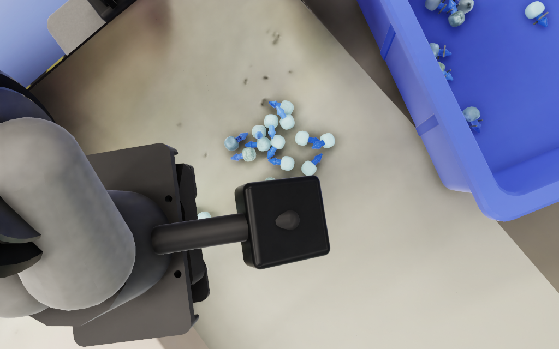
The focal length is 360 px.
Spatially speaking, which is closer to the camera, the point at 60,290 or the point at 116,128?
the point at 60,290

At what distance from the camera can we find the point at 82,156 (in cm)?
9.9

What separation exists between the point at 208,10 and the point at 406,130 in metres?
0.22

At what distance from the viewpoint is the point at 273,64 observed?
331 millimetres

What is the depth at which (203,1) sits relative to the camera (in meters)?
0.34

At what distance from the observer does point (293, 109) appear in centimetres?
32.7

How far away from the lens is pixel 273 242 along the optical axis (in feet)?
0.56

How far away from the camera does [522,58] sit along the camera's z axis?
30.7 centimetres

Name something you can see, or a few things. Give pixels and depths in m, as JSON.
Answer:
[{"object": "mottled rounded cap", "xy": [455, 20], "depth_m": 0.304}, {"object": "pale cyan rounded cap", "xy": [302, 137], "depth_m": 0.314}]

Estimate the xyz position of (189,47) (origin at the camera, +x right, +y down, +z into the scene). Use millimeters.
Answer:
(-86, -121, 340)

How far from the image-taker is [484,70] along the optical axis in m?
0.31

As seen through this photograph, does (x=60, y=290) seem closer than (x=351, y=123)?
Yes

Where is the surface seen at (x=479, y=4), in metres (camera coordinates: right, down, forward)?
(0.176, -0.150, 0.314)

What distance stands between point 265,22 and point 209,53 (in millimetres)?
60

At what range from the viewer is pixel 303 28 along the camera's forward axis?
0.33 metres

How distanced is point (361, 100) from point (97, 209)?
0.855ft

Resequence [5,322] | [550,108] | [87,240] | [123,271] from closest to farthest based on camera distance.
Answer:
1. [87,240]
2. [123,271]
3. [5,322]
4. [550,108]

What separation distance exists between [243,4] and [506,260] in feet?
1.07
